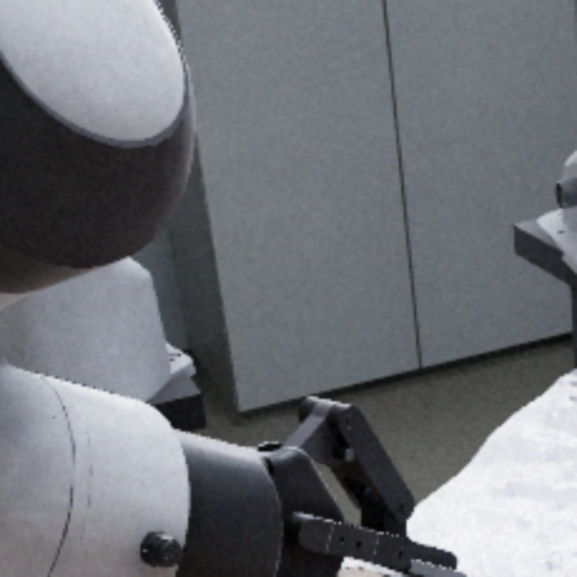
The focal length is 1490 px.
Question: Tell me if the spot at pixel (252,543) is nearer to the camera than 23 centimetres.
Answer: No.

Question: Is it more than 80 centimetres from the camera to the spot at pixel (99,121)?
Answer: No.

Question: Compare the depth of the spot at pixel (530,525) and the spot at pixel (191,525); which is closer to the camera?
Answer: It looks like the spot at pixel (191,525) is nearer.

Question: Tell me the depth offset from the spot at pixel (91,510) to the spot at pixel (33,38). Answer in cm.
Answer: I'd say -6.9 centimetres.

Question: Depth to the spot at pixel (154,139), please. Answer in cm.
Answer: The spot at pixel (154,139) sits about 40.2 centimetres away.

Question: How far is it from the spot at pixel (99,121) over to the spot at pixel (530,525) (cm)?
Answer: My estimate is 38.0 centimetres.

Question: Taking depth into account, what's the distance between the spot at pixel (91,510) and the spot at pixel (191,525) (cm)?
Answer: Estimated: 4.5 centimetres.

